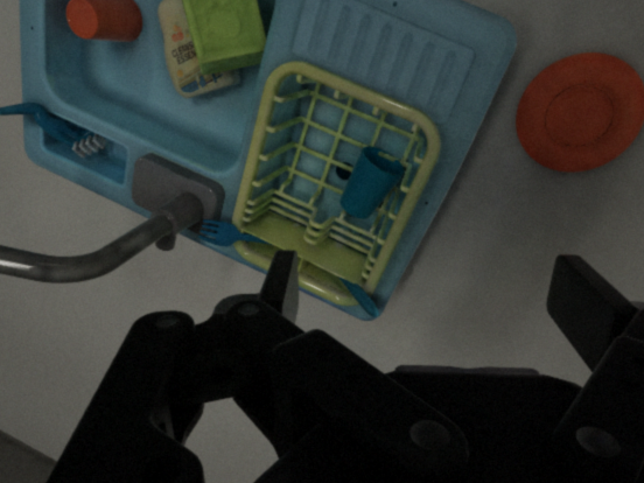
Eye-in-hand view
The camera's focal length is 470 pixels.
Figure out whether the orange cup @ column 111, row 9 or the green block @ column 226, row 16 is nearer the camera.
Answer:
the green block
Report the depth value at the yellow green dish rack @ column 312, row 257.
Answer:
417 millimeters
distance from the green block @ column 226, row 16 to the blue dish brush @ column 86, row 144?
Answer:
194 millimeters
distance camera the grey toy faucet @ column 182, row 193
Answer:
412 millimeters
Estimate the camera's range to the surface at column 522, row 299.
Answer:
479 millimeters
